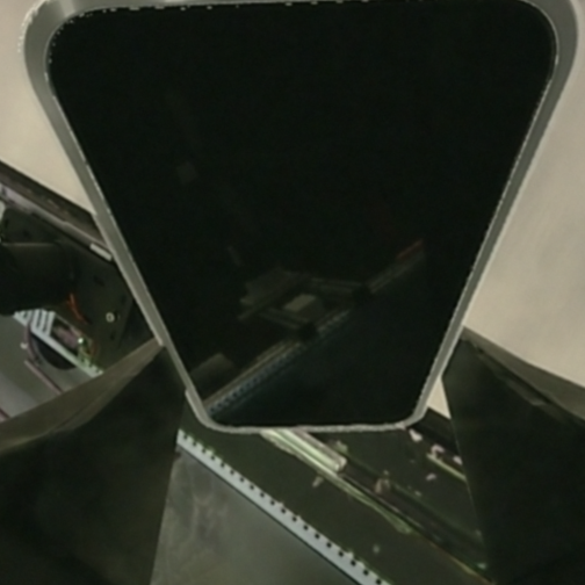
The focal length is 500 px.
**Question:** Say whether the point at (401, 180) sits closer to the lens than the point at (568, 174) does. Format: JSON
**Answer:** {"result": true}

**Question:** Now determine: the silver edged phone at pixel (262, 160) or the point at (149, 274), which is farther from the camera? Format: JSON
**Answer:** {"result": "point at (149, 274)"}

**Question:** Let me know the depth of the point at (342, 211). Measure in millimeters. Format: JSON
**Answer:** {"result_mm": 90}

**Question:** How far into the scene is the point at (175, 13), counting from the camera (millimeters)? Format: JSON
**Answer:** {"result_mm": 61}

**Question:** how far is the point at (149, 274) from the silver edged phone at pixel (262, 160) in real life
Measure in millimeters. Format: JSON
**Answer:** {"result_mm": 39}

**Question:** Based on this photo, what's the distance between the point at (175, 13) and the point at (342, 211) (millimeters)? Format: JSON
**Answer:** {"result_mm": 42}

